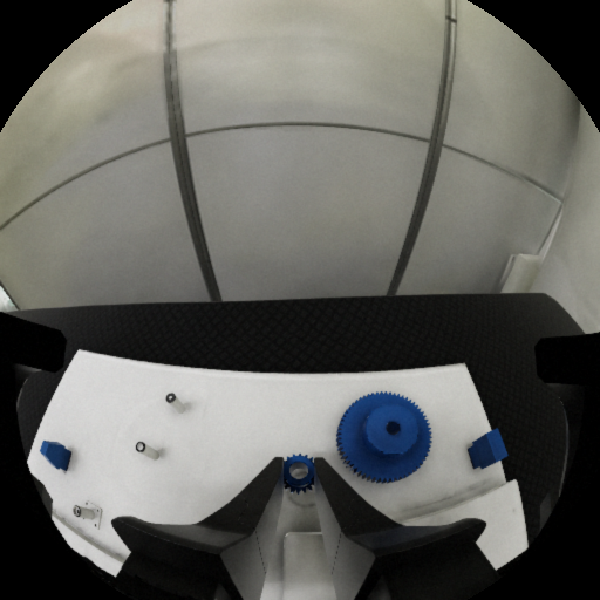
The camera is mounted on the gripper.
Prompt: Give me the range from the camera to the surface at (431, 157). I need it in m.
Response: 0.736 meters

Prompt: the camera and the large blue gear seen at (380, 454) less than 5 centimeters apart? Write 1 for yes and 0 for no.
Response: 0

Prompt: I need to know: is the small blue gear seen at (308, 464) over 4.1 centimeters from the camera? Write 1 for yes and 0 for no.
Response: 1

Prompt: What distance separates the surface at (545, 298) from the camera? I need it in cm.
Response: 24.6 centimeters

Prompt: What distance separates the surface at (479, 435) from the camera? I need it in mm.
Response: 118 millimeters

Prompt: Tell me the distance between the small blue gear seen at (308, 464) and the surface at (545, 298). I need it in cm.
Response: 44.7 centimeters

